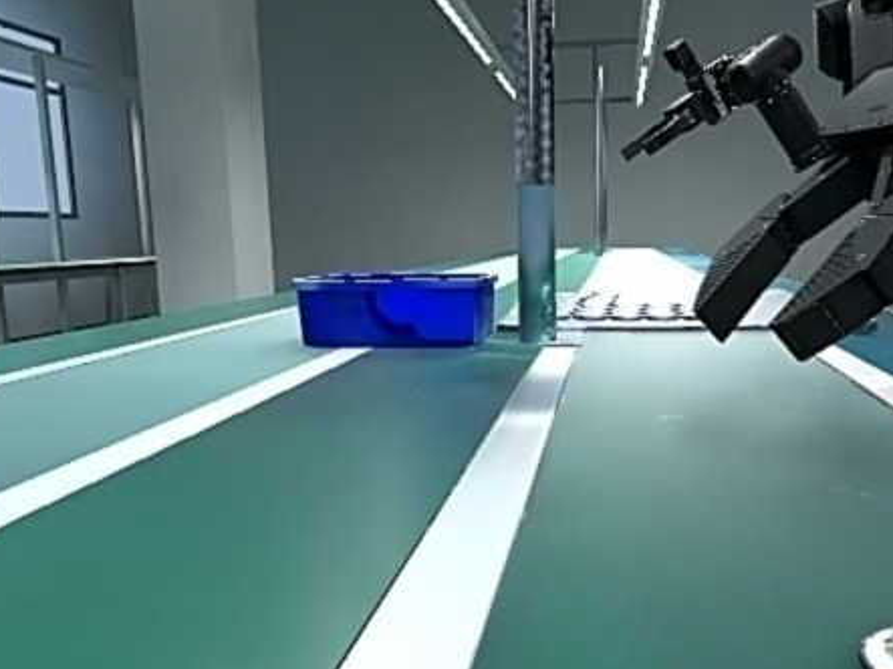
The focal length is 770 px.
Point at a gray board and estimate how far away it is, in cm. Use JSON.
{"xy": [617, 325], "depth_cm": 96.6}
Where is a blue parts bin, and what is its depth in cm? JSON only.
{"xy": [375, 305], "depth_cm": 83.4}
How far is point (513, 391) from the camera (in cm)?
60.2
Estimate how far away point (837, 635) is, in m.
0.239
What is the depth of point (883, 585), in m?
0.272
